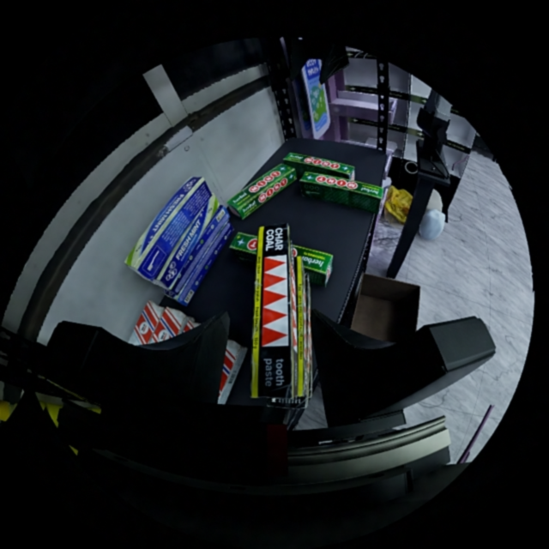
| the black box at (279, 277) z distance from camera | 8 inches |
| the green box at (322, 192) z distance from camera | 18 inches |
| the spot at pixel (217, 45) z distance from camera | 12 inches |
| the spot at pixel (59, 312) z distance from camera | 9 inches |
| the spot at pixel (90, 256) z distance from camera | 11 inches |
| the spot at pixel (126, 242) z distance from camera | 13 inches |
